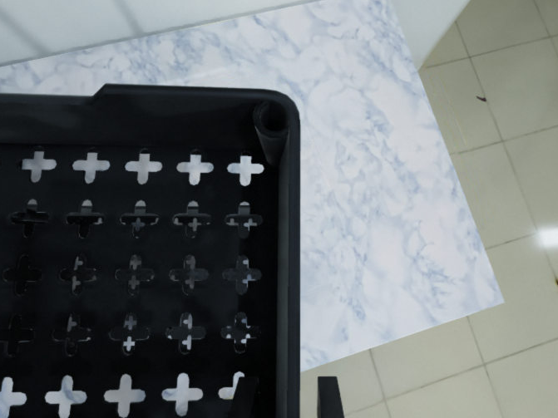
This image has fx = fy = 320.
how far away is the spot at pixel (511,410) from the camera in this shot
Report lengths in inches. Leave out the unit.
44.7
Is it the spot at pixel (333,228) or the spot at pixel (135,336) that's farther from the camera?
spot at pixel (333,228)
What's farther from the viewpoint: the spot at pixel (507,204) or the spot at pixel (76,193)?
spot at pixel (507,204)
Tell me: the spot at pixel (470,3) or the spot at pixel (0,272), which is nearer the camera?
spot at pixel (0,272)
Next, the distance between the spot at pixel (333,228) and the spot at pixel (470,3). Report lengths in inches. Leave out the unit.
59.4
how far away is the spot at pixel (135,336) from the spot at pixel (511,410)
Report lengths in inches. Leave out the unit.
54.4
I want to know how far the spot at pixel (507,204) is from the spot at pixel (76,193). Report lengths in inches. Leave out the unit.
59.1
